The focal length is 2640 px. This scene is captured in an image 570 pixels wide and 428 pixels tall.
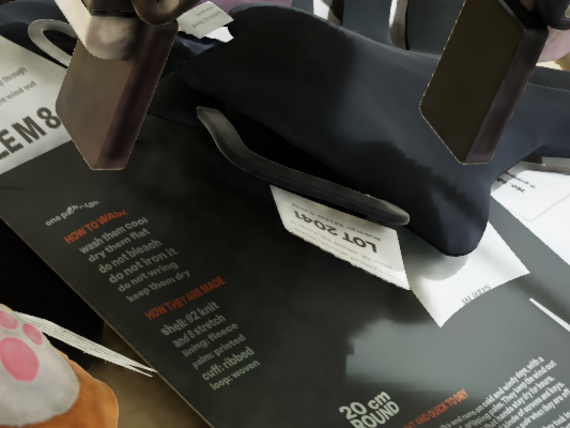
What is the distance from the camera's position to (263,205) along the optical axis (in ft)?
2.16

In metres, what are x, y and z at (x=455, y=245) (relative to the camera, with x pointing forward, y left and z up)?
(0.649, -0.042, -0.008)

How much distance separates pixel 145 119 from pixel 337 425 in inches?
3.98

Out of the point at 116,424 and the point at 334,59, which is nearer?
the point at 116,424

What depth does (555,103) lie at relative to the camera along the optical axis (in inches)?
29.02

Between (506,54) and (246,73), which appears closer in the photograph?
(506,54)

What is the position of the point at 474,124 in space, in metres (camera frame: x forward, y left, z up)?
(0.576, -0.041, 0.019)

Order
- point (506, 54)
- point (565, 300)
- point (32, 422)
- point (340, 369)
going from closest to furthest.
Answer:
point (32, 422)
point (506, 54)
point (340, 369)
point (565, 300)

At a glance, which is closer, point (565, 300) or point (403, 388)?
point (403, 388)

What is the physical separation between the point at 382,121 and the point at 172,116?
0.06 metres

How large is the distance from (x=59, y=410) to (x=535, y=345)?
0.572ft

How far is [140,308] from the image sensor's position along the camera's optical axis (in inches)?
24.27

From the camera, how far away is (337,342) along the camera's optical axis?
632 millimetres

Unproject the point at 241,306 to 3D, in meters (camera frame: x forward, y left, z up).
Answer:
(0.629, 0.010, -0.022)

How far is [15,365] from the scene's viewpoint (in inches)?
20.42

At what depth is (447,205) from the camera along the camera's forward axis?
2.149 feet

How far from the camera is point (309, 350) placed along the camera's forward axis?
62.7 centimetres

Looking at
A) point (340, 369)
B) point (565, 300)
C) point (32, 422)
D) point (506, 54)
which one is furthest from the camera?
point (565, 300)

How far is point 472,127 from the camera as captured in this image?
0.58 m

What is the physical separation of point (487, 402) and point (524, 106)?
120 millimetres

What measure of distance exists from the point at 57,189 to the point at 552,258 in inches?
5.26

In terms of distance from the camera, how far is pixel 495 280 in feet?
2.19

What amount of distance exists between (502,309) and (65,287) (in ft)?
0.37
